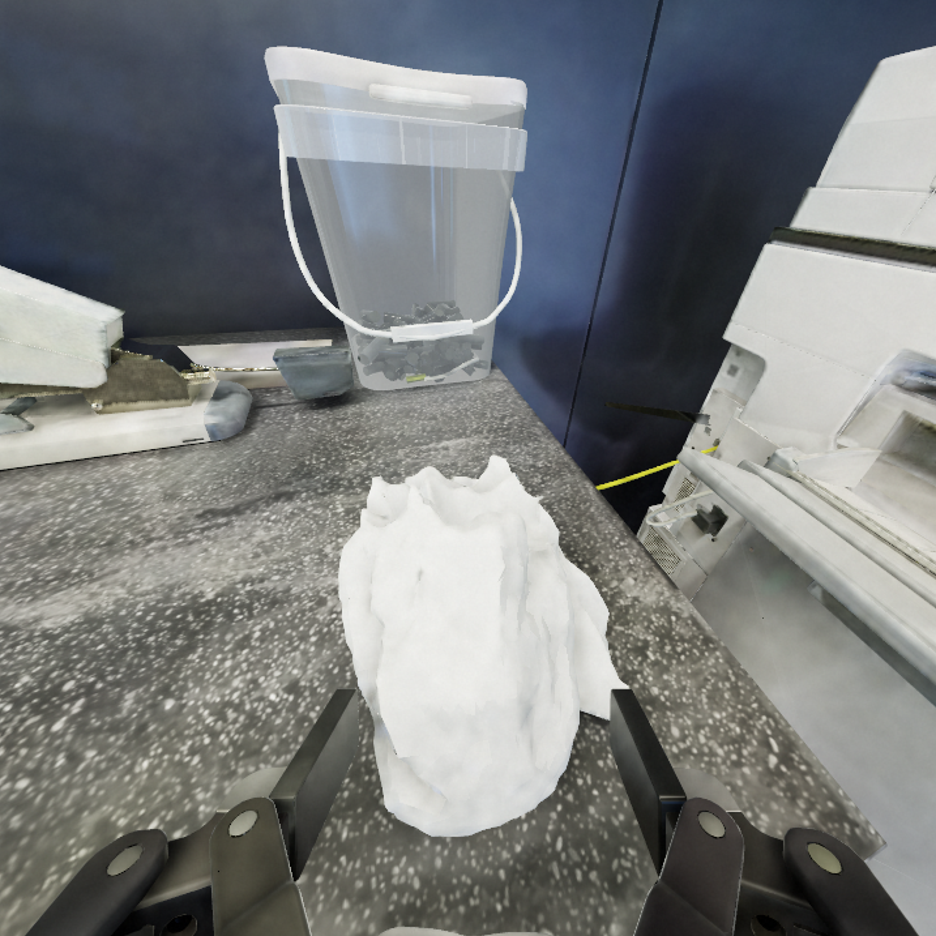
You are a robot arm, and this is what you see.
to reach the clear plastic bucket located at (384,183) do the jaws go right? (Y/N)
N

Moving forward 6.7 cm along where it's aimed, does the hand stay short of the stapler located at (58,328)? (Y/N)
Y

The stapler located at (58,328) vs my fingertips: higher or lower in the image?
higher

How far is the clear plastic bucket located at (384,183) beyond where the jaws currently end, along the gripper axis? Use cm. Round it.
15

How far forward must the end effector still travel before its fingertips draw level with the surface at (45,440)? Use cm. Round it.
14

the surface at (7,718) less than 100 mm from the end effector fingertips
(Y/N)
N

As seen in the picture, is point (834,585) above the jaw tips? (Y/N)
Y

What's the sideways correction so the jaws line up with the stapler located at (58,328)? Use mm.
left by 298

